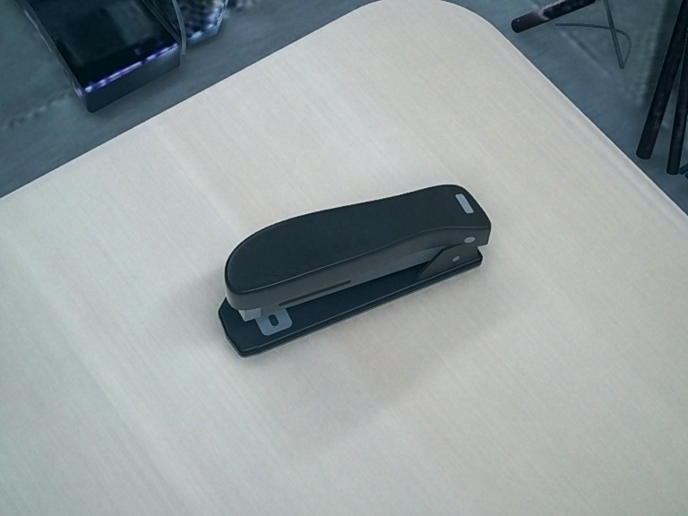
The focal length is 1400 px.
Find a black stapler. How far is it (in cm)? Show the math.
Position in the image: (279, 279)
Endpoints: (219, 307), (479, 204)
Span in pixels = √((479 − 219)² + (307 − 204)²) = 280 px
Real span ≈ 12.2 cm
Distance = focal length × real span ÷ span in pixels = 1400 × 12.2 ÷ 280 = 61.0 cm
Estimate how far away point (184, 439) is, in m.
0.586
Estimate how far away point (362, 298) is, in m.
0.618
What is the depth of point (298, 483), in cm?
57.7
